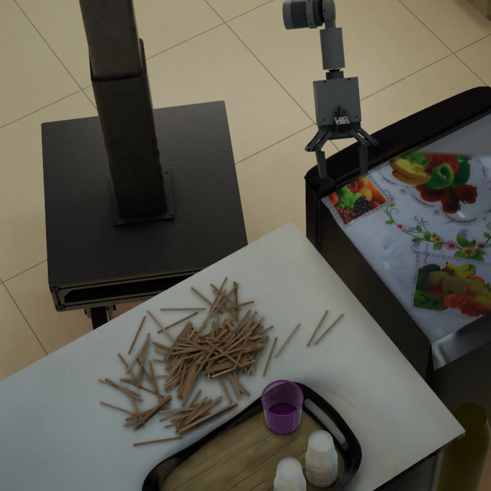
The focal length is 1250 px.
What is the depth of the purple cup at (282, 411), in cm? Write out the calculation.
Actual size ~ 12.6 cm
Opposite edges: (282, 380), (282, 435)
Apparent size = 435 - 380 = 55 px
Depth = focal length * actual size / apparent size = 1250 * 12.6 / 55 = 286.4 cm
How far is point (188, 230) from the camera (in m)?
3.573
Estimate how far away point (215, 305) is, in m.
2.957
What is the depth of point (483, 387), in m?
3.190
